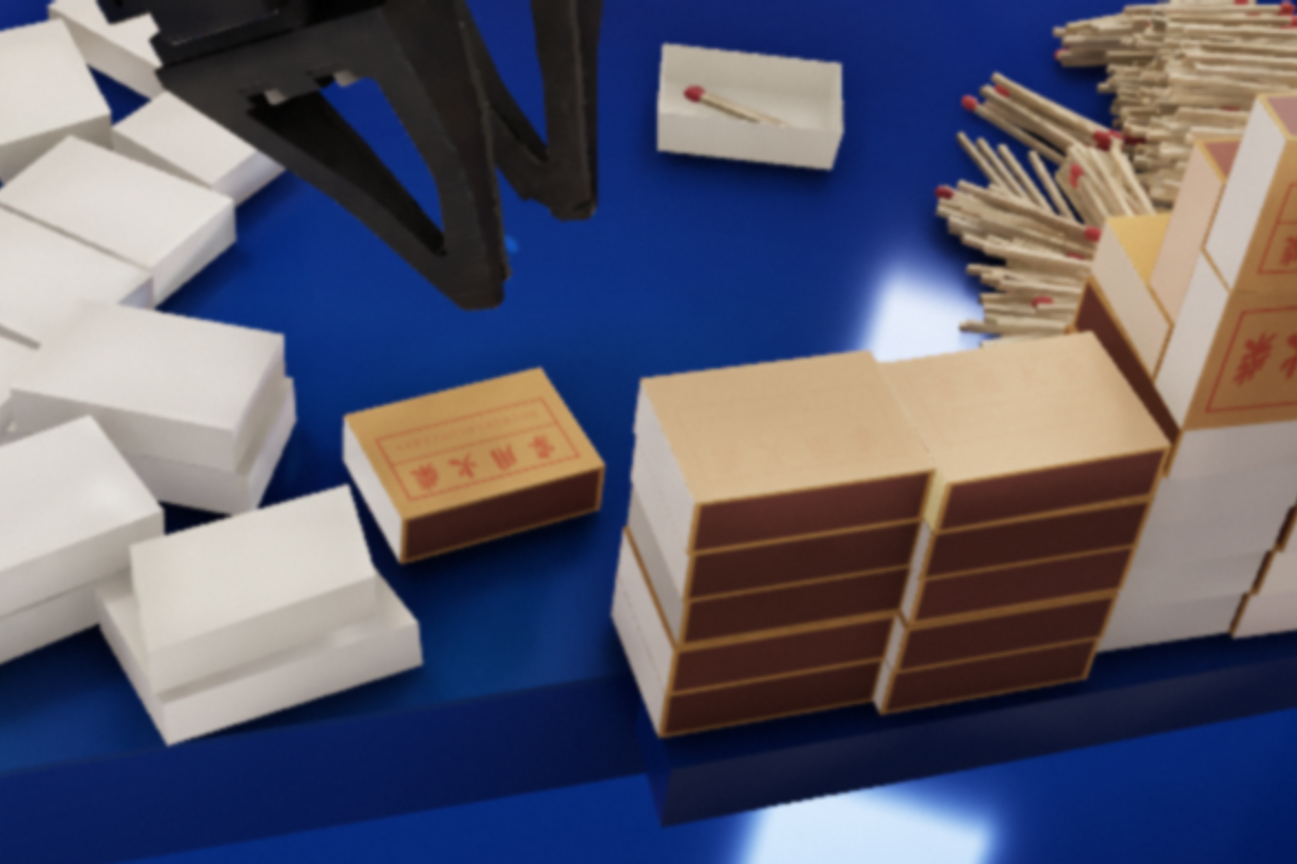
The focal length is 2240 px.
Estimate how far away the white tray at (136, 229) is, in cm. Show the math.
Physical span ≈ 5.2 cm
Edge pixels: (41, 157), (209, 261)
Span in the image = sqrt((209 - 41)^2 + (261 - 157)^2) = 198 px
Depth = focal length * physical span / span in the image = 2240 * 5.2 / 198 = 58.8 cm
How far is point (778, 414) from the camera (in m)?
0.441
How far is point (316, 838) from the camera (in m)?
1.160
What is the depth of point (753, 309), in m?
0.579
